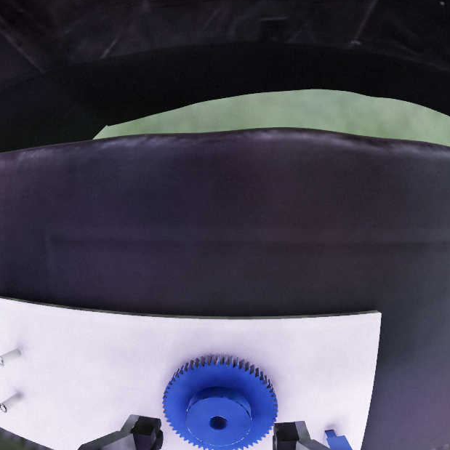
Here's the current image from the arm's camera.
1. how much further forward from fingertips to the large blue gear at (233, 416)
roughly 0.6 cm
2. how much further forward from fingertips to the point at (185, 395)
roughly 1.6 cm
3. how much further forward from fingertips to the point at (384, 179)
roughly 3.3 cm
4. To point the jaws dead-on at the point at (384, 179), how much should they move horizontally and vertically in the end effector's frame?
right 9.4 cm; up 12.7 cm
